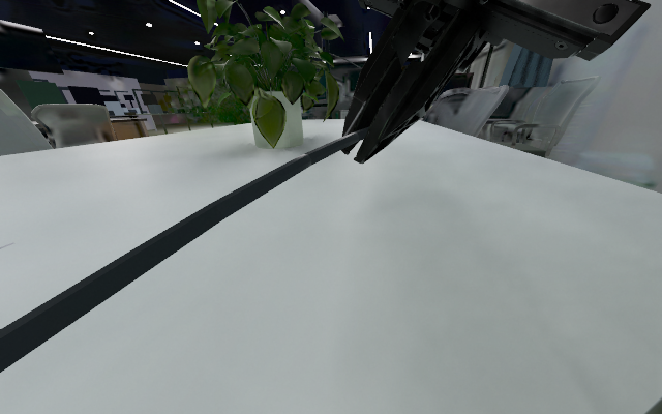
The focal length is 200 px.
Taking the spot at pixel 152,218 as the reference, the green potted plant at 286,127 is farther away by 11.5 inches.
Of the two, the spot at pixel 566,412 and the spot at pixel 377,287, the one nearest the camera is the spot at pixel 566,412.
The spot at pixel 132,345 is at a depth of 3.4 inches.
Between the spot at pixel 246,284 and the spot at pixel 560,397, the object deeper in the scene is the spot at pixel 246,284.
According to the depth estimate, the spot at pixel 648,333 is 3.4 inches from the camera.
